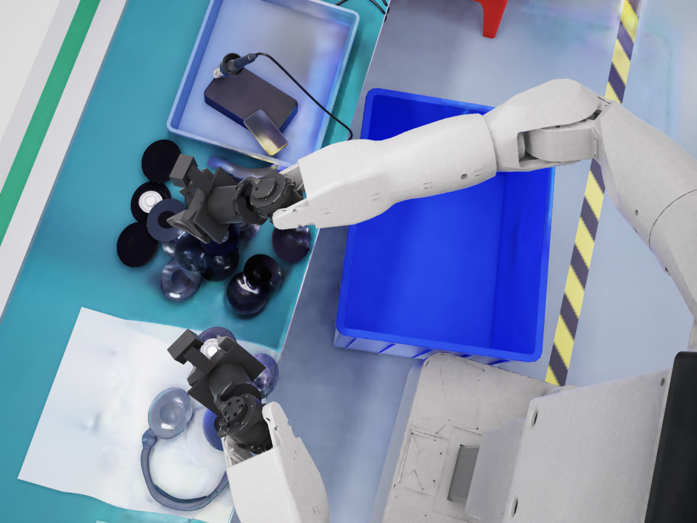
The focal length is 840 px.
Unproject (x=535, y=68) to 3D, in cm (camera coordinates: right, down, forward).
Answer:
(52.6, -54.4, 237.4)

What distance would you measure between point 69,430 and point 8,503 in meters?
0.142

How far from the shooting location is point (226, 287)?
4.749 ft

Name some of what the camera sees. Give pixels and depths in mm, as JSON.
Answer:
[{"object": "speaker plate", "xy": [132, 244], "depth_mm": 1434}, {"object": "small rounded rectangular slab", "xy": [267, 128], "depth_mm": 1485}, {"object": "dark blue-grey headphones", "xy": [166, 418], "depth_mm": 1362}, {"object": "soldering iron stand", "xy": [250, 92], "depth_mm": 1503}]

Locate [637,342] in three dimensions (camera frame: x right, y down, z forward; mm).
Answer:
(761, 213, 2216)

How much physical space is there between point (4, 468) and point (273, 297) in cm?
51.0

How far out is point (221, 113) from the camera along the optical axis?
4.979 feet

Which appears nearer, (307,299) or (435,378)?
(435,378)

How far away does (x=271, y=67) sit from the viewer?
1.548 metres

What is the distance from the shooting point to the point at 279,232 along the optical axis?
146.5 cm

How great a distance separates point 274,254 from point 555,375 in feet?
3.324

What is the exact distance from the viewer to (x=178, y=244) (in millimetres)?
1428

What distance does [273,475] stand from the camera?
107.9 cm

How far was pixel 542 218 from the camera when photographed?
1.918 meters

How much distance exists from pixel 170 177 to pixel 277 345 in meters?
0.360

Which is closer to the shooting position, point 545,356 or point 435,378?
point 435,378

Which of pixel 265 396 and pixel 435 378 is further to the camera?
pixel 435 378

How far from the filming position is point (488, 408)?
1.877m
